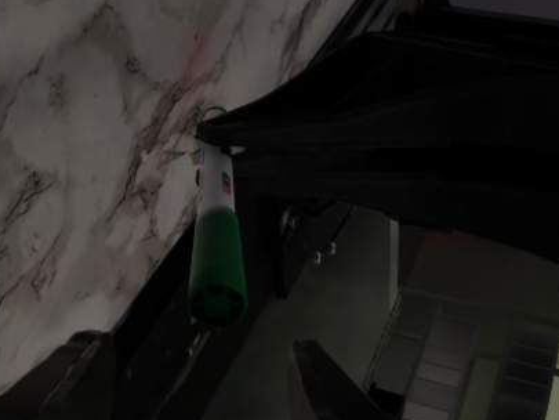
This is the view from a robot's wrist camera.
Input: Need depth of point 206,8 from the camera. Measure in centimeters.
Output: Estimated at 45.2 cm.
Input: What's the distance between the green cylinder at 216,288 and point 206,8 in centimeters?
Output: They're about 32.8 cm apart.
Input: Which object, point 118,191 or the green cylinder at 216,288, has more distance to the camera?
Output: Point 118,191.
Input: Which of the two, point 443,82 or point 35,119, is further from the camera?
Output: Farther: point 35,119
Input: Find the real distance, not the image one, between point 35,119 and point 312,241. Measure in centimeters.
Output: Estimated: 39.8 cm.
Input: Give me the range from the camera to point 312,241. Measure in centimeters.
Output: Maybe 69.3 cm.
Input: What's the z-distance of point 4,159 from the camera in centimeters?
Output: The depth is 31.1 cm.
